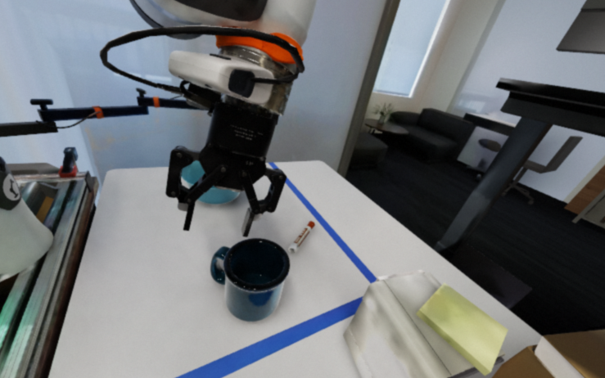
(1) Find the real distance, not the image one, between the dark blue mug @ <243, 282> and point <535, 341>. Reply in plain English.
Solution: Best guess: 56.7 cm.
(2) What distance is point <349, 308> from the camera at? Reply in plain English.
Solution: That's 42.3 cm.
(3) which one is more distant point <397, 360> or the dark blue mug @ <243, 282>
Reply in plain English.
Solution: Farther: the dark blue mug @ <243, 282>
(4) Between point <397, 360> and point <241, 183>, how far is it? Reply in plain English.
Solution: Roughly 28.3 cm in a straight line.
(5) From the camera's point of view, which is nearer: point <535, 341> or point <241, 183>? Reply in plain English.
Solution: Point <241, 183> is closer.
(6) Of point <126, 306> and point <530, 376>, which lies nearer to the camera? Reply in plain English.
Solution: Closer: point <530, 376>
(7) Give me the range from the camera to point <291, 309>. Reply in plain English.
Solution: Close to 39.9 cm.
